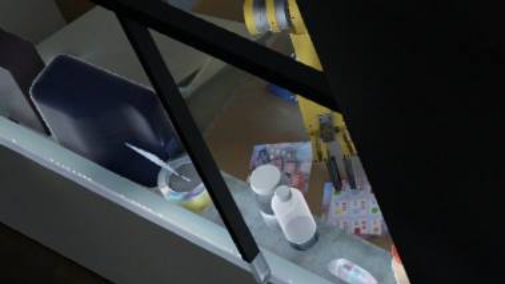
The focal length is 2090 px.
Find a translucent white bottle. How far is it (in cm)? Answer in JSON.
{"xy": [295, 230], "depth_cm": 369.3}
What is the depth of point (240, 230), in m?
3.551
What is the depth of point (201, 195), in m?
3.821
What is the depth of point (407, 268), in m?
2.975
